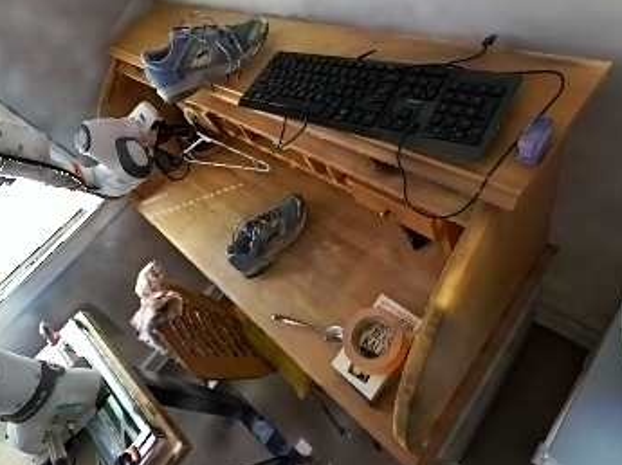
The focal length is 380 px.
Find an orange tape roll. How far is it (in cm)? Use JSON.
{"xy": [354, 330], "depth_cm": 73.1}
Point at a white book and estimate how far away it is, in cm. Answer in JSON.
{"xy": [372, 384], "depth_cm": 70.8}
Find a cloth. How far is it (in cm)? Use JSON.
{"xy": [154, 303], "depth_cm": 94.7}
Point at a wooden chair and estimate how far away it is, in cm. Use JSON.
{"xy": [224, 359], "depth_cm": 100.8}
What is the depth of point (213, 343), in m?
1.060
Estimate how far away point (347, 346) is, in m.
0.717
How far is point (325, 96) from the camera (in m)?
0.587
